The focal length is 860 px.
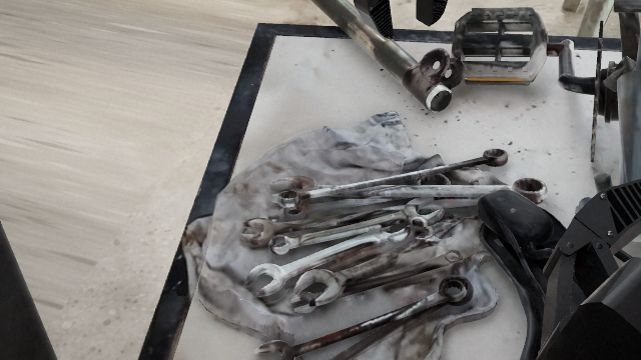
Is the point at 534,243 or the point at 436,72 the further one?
the point at 436,72

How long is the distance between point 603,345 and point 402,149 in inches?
20.59

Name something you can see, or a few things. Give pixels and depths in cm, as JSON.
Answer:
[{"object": "silver open end wrench", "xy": [302, 265], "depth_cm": 68.0}, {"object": "thin shiny wrench", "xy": [293, 201], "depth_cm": 70.3}, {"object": "seat post", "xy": [422, 86], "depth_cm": 81.6}, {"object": "long wrench", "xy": [344, 354], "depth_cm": 61.8}]

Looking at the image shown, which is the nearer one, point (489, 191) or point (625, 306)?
point (625, 306)

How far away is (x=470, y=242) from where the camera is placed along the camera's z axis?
69.5 centimetres

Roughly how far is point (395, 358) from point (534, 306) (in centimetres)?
10.7

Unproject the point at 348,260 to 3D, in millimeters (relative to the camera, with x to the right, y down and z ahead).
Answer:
(22, 65, 688)

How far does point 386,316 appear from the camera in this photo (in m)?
0.635

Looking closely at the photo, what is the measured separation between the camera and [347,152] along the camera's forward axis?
0.782m

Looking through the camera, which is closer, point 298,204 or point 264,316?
point 264,316

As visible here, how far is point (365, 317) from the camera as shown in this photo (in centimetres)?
64.5

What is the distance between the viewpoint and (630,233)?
421 mm

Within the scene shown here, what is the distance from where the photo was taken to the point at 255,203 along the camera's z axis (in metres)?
0.734

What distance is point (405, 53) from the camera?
2.799ft

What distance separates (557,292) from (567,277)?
1.0 centimetres

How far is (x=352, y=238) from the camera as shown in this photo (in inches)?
27.54

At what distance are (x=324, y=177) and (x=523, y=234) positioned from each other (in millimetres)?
189

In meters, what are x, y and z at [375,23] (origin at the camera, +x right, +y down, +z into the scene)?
(0.050, -0.145, 0.790)
